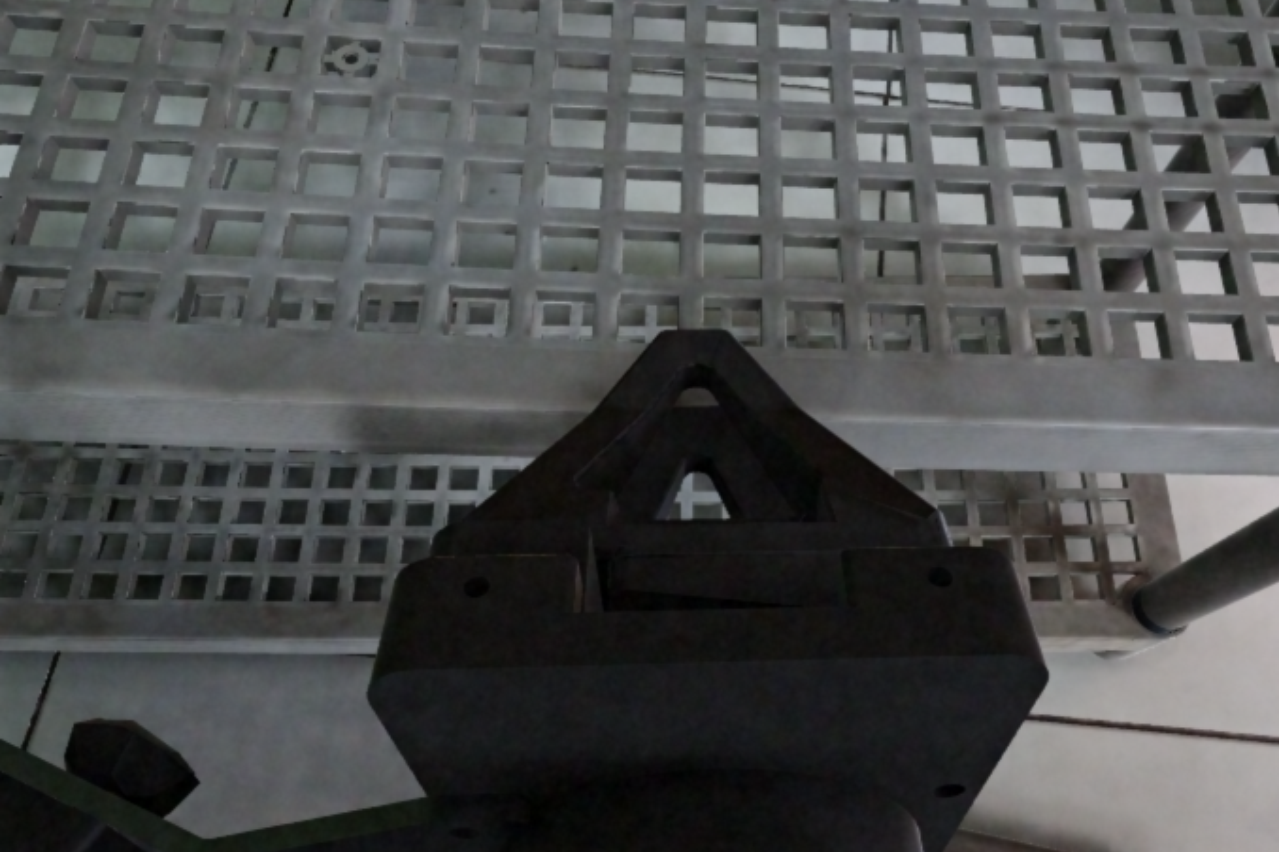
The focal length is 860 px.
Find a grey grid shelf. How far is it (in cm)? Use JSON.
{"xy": [114, 619], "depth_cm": 38.9}
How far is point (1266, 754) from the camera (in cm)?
43.0
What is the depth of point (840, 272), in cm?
21.2
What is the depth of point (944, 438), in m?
0.20
